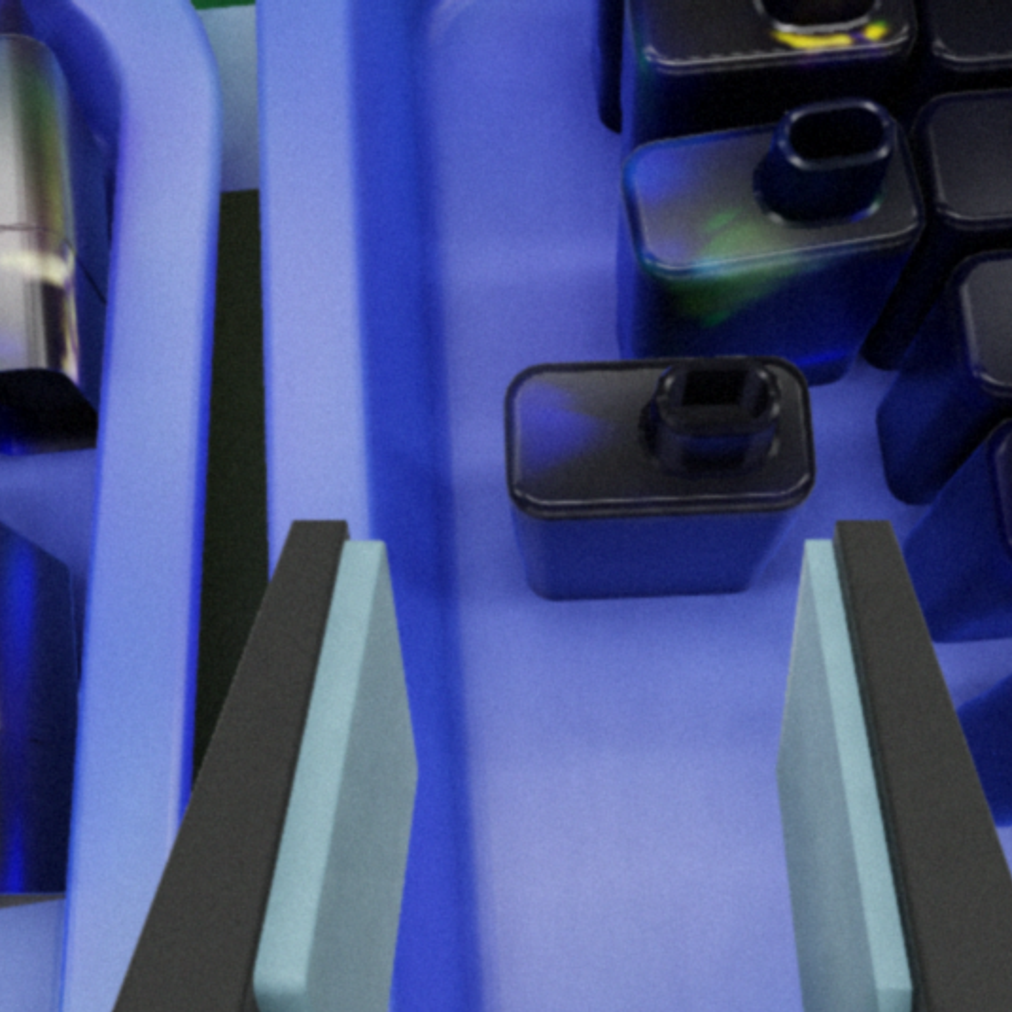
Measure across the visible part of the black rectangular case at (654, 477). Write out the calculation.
True size ≈ 4.3 cm
Edges: (505, 484), (816, 471)
Size in the image = √((816 − 505)² + (484 − 471)²) = 311 px
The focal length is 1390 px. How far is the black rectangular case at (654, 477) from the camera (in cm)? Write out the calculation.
Depth = focal length × true size ÷ size in the image = 1390 × 4.3 ÷ 311 = 19.2 cm
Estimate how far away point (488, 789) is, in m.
0.236
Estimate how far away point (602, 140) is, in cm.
26.7
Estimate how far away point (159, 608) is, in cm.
20.9
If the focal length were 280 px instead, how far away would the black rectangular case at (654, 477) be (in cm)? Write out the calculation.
Depth = focal length × true size ÷ size in the image = 280 × 4.3 ÷ 311 = 3.9 cm
